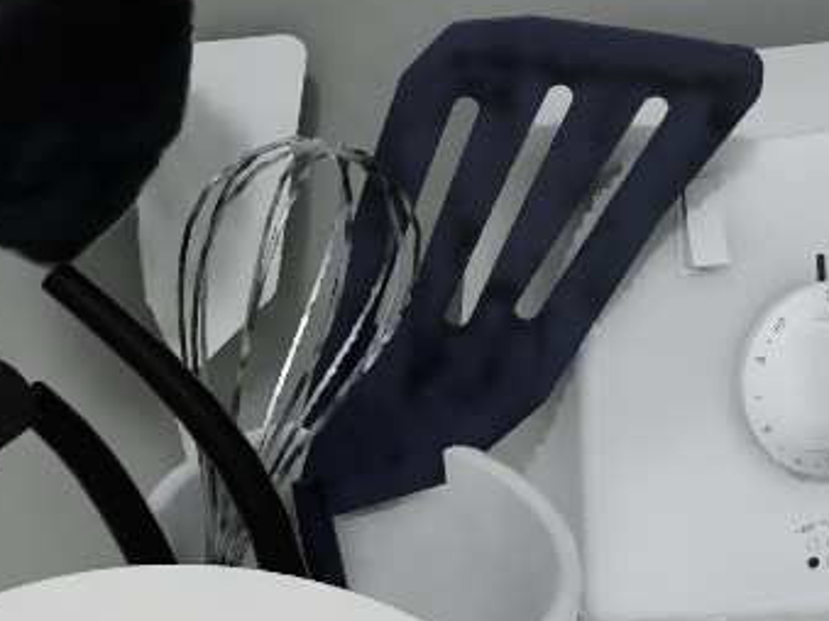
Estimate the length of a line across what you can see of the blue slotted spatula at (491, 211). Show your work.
Physical size: about 16.2 cm
Edges: (291, 498), (621, 27)
Size in the image = sqrt((621 - 291)^2 + (498 - 27)^2) = 575 px
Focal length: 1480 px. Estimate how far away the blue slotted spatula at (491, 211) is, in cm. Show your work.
Depth = focal length * physical size / size in the image = 1480 * 16.2 / 575 = 41.7 cm
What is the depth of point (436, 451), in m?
0.417
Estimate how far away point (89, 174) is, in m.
0.368
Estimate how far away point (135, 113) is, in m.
0.368
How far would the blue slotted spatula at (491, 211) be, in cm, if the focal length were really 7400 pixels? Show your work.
Depth = focal length * physical size / size in the image = 7400 * 16.2 / 575 = 208.5 cm
